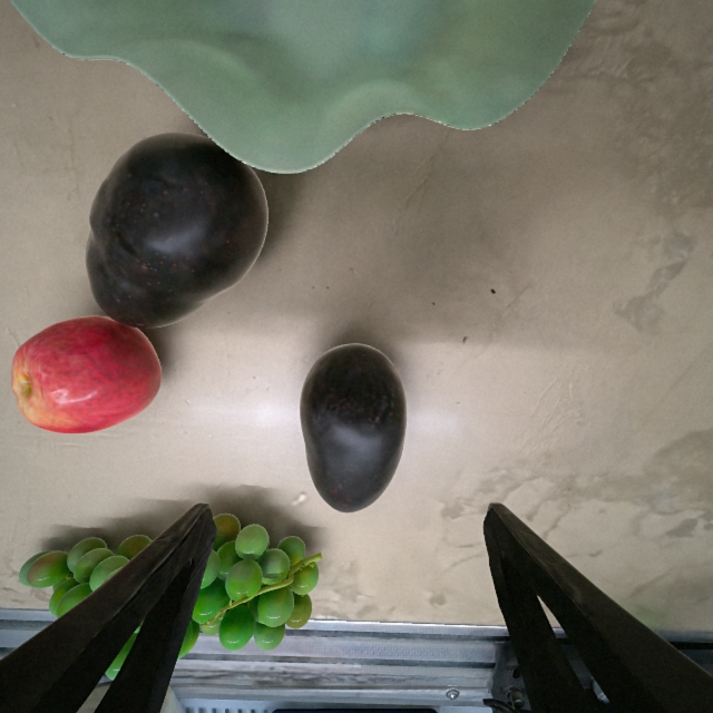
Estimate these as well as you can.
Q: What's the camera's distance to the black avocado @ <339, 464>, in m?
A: 0.138 m
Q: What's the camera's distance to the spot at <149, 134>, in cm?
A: 14.7 cm
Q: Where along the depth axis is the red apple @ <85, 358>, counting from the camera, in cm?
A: 12.8 cm
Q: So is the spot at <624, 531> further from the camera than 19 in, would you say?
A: no
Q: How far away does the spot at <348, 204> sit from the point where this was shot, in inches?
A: 6.1 in
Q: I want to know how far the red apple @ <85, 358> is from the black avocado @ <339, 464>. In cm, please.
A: 12.0 cm
